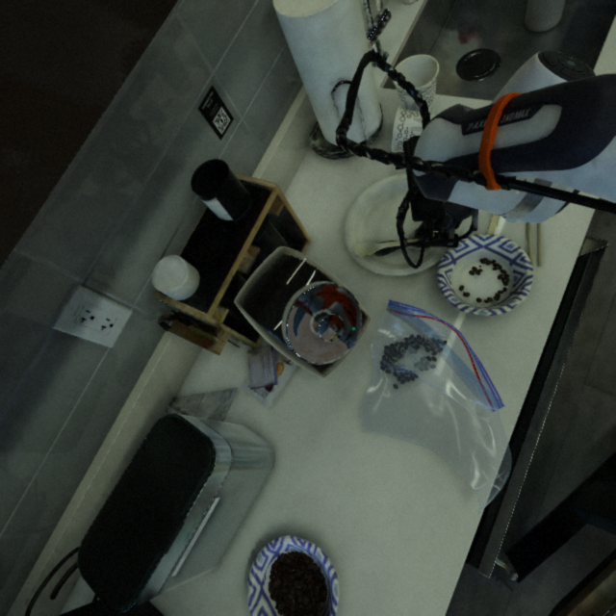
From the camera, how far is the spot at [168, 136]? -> Roughly 642 millimeters from the viewpoint.
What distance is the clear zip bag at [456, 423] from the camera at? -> 616 millimeters or so.
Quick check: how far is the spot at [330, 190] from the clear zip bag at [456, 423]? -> Looks like 550 millimeters.
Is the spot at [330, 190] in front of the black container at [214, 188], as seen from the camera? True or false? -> false
